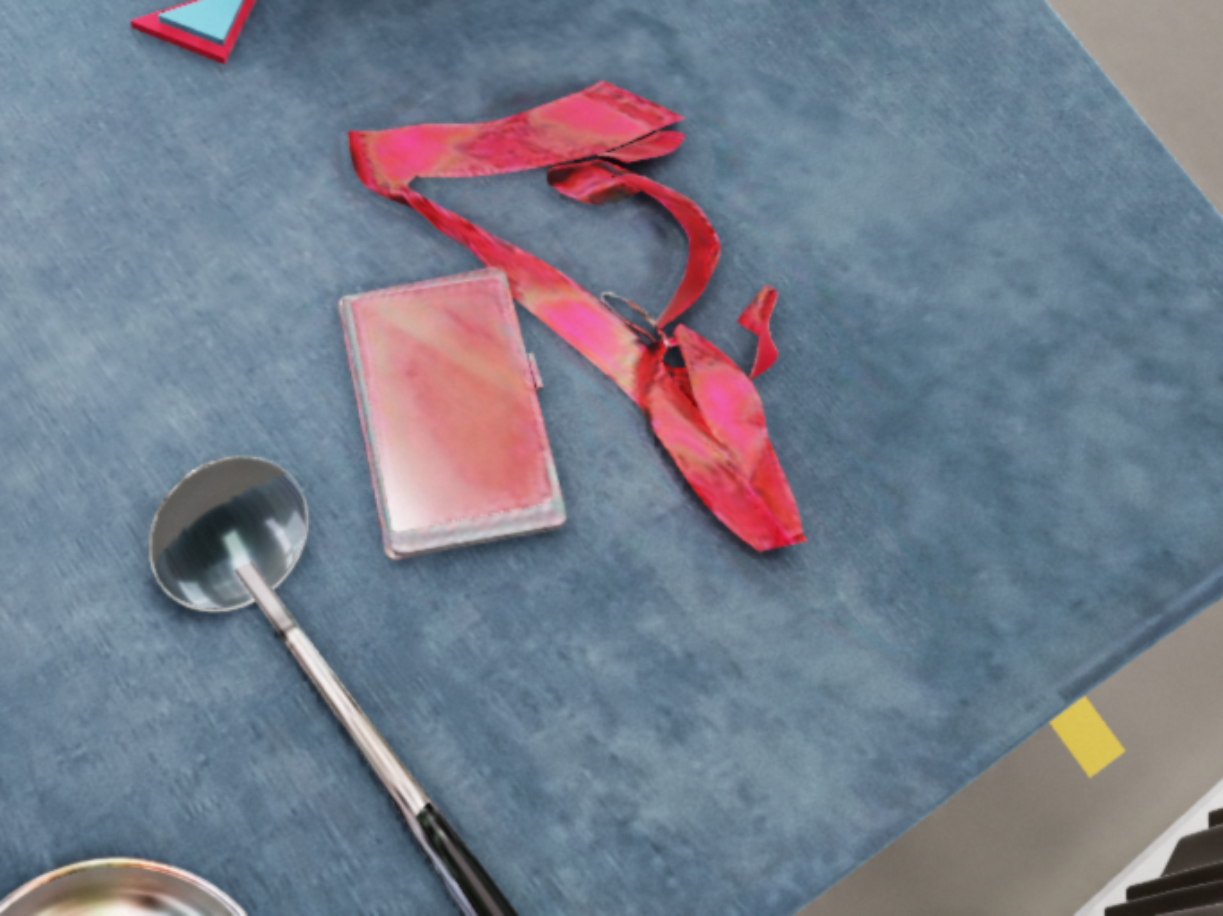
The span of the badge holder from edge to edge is 8.2 cm.
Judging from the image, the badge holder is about 12.9 cm long.
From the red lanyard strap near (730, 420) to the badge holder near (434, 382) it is 13.7 cm.
